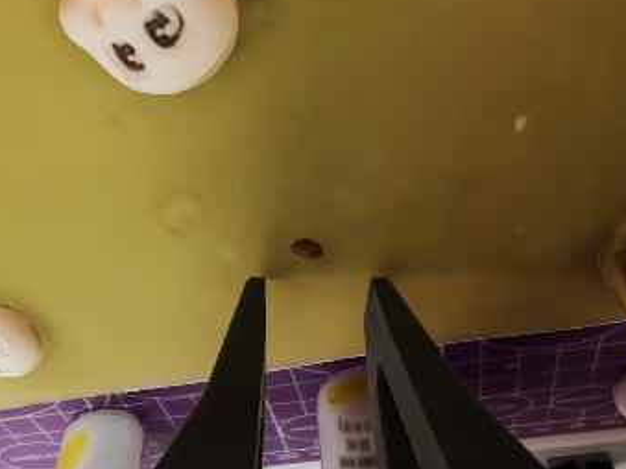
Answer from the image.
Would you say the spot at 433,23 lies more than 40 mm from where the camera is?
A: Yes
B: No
A: Yes
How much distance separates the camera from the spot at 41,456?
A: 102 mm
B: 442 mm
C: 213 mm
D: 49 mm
C: 213 mm
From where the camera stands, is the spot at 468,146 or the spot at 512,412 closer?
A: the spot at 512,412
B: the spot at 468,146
B: the spot at 468,146
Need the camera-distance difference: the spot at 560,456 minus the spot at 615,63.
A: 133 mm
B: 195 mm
A: 133 mm
